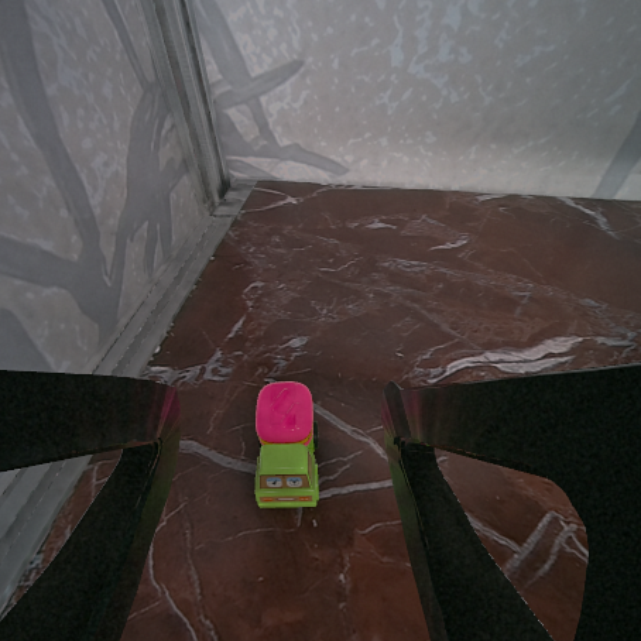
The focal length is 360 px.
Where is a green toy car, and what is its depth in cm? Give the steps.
Location: (281, 479)
Edges: (287, 381), (287, 506)
Size in pixels = 506 - 381 = 125 px
True size ≈ 5.4 cm
Depth = focal length × true size / size in pixels = 360 × 5.4 / 125 = 15.6 cm
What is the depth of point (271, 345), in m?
0.229
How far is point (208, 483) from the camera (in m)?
0.176
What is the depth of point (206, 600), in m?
0.146
